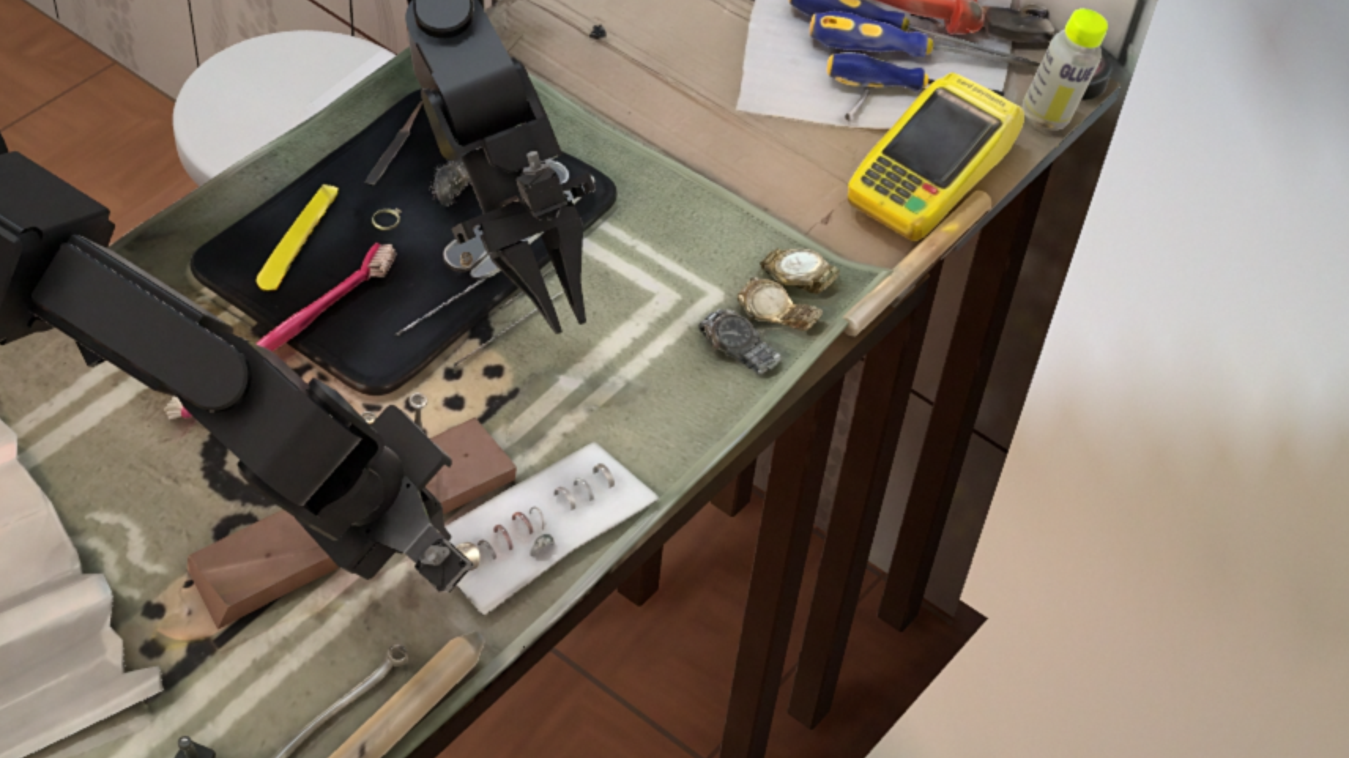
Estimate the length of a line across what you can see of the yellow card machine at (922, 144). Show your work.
Actual size ≈ 8.6 cm
Edges: (896, 121), (970, 187)
Size in the image = √((970 - 896)² + (187 - 121)²) = 99 px
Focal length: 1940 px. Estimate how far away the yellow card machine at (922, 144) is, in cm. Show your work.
Depth = focal length × actual size / size in the image = 1940 × 8.6 / 99 = 168.5 cm
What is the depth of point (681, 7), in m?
1.80
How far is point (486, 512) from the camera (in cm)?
141.9
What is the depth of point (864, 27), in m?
1.76
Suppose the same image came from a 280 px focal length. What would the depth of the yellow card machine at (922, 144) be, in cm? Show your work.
Depth = focal length × actual size / size in the image = 280 × 8.6 / 99 = 24.3 cm
